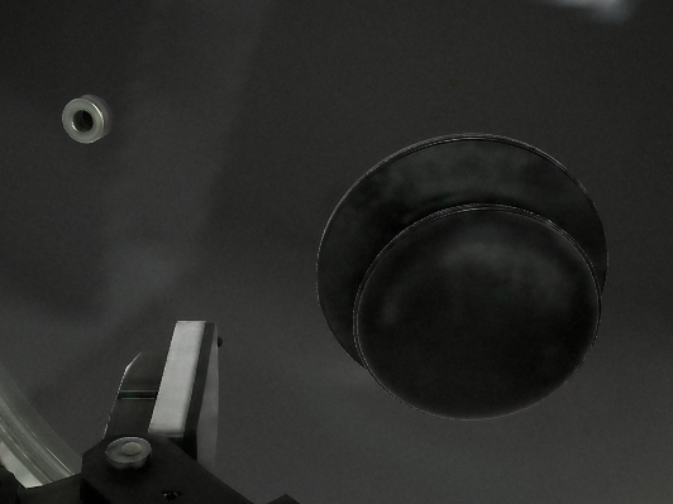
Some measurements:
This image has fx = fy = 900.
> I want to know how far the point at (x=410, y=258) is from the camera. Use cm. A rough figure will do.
~16 centimetres
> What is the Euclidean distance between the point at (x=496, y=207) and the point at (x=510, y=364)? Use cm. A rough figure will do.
~3 centimetres
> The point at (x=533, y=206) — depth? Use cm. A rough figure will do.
~18 centimetres
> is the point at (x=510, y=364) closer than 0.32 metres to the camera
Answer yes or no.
yes
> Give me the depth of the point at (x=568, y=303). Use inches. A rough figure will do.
~6 inches
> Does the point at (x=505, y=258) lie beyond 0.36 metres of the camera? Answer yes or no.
no
